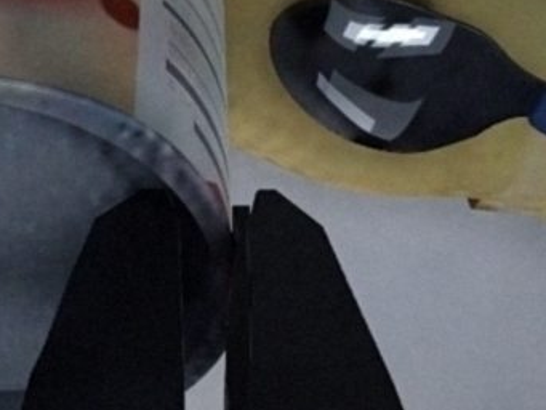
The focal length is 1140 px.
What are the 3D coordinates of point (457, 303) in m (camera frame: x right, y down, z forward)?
(0.046, 0.025, 0.290)

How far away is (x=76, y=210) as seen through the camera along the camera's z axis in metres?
0.135

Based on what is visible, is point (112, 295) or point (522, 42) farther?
point (522, 42)

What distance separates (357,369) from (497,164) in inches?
4.57

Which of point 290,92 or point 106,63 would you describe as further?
point 290,92

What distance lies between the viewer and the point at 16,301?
14.6 centimetres

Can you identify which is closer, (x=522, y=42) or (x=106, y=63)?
(x=106, y=63)

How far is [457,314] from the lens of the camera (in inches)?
11.57

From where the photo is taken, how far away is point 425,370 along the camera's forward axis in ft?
1.023

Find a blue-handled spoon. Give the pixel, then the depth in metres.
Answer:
(340, 40), 0.200 metres

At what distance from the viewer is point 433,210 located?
26.4 centimetres

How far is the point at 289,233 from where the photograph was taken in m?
0.127

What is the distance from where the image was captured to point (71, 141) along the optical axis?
0.127 m

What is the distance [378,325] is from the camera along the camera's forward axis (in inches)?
11.65

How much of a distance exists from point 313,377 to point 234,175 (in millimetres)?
143

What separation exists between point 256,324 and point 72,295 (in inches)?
0.77

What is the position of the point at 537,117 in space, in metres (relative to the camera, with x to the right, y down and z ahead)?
(0.049, -0.016, 0.214)
